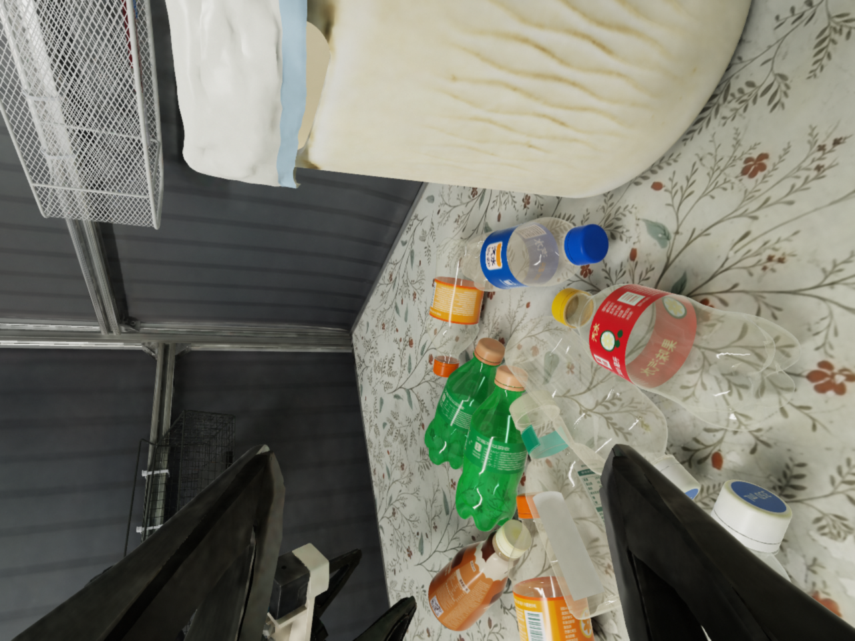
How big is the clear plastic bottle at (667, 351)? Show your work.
Physical span ~ 14.5 cm
Endpoints: (565, 323), (794, 387)
Span in pixels = sqrt((794 - 565)**2 + (387 - 323)**2) = 238 px
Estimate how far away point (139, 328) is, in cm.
86.1
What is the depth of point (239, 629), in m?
0.08
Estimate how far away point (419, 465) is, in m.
0.67
